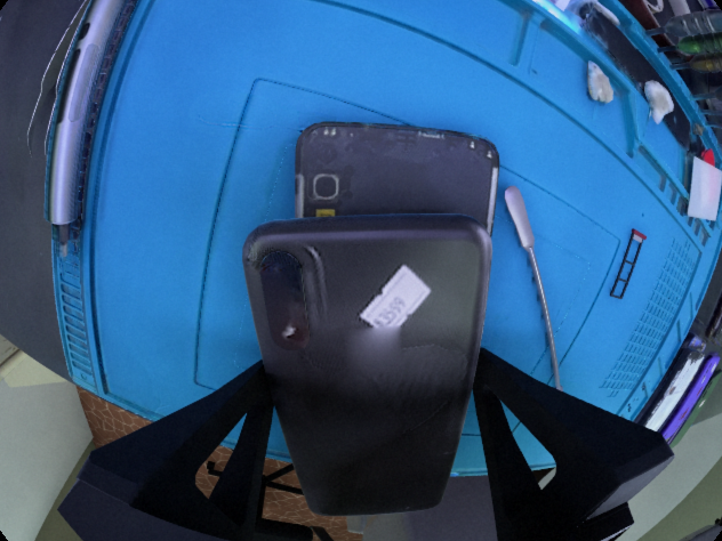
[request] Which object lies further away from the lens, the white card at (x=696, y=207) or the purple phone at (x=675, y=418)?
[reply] purple phone
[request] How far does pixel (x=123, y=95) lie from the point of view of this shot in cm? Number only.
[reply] 8.4
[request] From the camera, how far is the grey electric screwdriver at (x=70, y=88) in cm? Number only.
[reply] 6.5
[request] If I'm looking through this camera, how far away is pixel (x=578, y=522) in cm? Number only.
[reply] 3.6
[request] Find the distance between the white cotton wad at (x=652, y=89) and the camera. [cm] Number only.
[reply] 8.4
